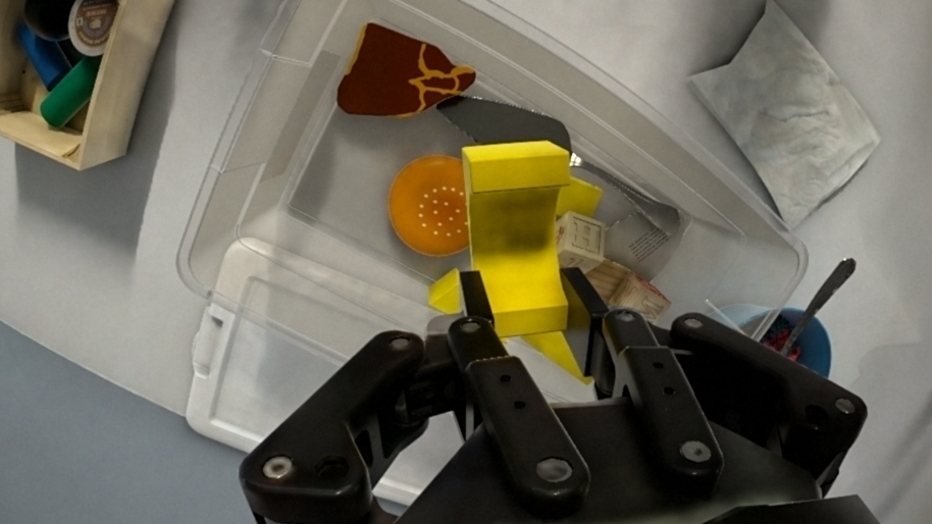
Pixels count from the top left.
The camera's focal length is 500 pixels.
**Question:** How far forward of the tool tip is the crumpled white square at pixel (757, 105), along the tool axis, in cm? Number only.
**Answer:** 18.4

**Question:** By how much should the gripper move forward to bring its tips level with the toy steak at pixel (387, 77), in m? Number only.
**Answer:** 0.172

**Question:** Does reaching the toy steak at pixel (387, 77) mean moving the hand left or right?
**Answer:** left

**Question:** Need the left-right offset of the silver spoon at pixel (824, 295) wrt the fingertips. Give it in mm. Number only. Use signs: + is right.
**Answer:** 280

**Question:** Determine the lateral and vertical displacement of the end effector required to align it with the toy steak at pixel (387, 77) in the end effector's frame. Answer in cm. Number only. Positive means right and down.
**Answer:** -5.5, -7.4

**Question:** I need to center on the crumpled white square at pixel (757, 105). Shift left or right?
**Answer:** right

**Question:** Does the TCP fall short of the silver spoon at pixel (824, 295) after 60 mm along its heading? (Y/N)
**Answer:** Y

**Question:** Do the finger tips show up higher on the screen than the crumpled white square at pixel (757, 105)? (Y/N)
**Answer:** N

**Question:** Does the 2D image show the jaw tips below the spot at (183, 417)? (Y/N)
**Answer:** N

